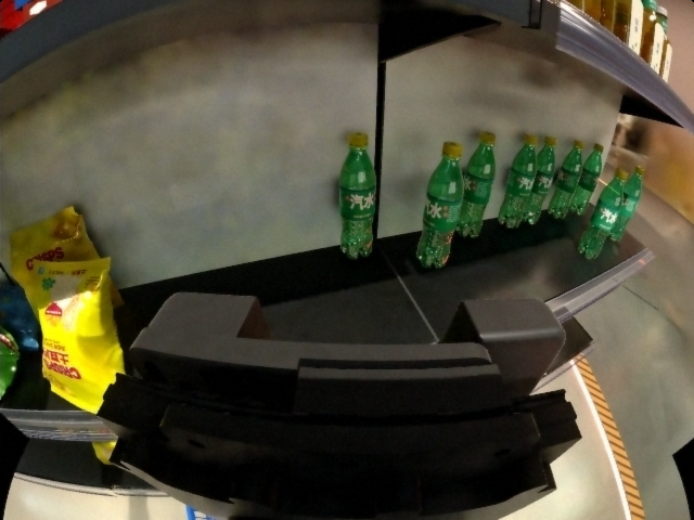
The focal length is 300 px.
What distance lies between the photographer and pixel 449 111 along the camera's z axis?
0.473 m

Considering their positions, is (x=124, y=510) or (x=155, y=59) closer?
(x=155, y=59)

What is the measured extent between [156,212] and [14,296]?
1.393 ft

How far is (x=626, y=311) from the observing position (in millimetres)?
1185

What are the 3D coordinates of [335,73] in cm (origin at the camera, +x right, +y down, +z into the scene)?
(-1.7, -28.2, 38.8)

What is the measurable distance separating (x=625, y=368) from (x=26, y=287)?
205.9cm

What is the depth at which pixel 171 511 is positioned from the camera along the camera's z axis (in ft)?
1.934

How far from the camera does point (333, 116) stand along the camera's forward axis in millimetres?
432

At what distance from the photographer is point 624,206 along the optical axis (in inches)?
21.85

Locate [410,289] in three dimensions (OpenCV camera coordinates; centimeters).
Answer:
(10.8, 5.1, 49.8)

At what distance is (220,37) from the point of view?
0.304 meters

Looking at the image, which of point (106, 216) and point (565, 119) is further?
point (565, 119)

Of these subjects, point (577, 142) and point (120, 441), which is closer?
point (120, 441)

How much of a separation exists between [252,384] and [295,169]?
1.525 ft

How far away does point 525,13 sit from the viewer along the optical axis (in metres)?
0.136

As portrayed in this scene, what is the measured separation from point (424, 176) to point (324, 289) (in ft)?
0.945

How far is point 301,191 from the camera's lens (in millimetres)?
499
